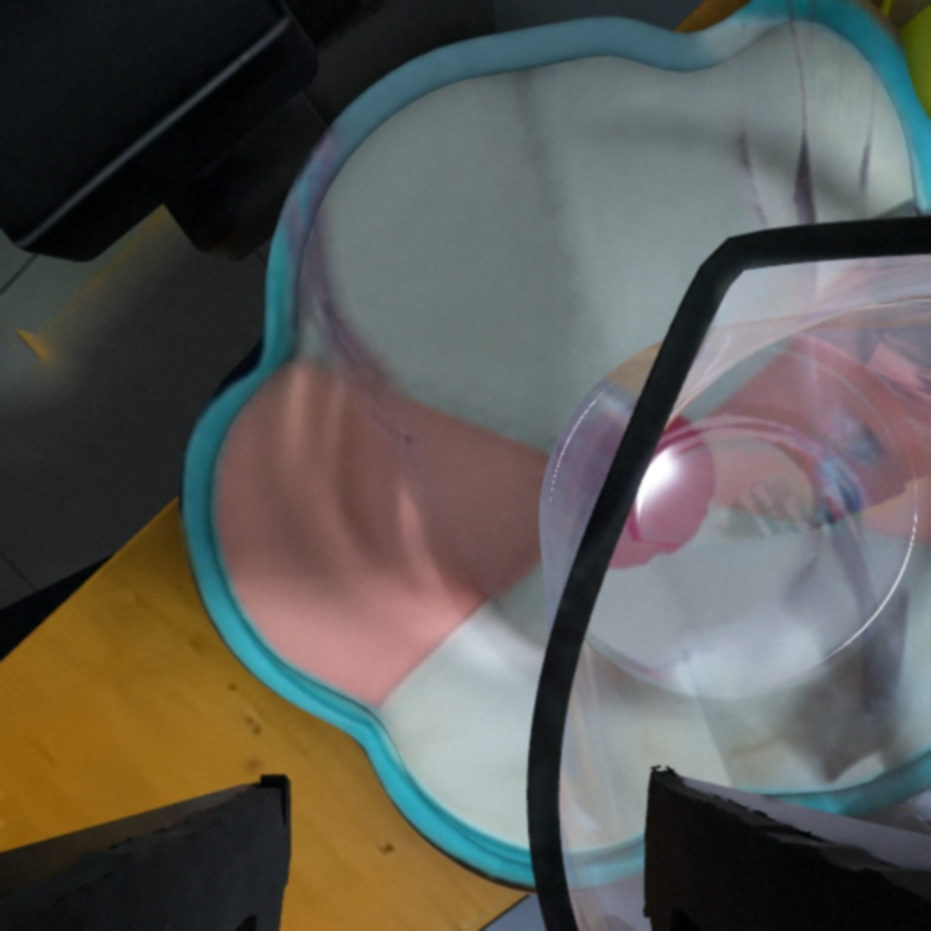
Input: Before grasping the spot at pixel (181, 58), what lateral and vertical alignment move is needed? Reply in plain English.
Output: It needs 11.9cm to the left and 17.8cm up.
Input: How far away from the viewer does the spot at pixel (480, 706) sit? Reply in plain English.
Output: The spot at pixel (480, 706) sits about 19.1cm away.
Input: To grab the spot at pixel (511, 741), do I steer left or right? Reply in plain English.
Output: Right, I think.
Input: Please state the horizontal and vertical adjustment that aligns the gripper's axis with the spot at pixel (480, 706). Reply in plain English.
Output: It's 0.4cm to the right and 3.5cm down in the gripper's frame.
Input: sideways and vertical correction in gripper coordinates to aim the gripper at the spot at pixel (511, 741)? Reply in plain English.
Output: Move 1.2cm to the right and 4.4cm down.
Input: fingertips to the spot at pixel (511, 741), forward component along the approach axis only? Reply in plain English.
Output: 10.8cm along the approach axis.
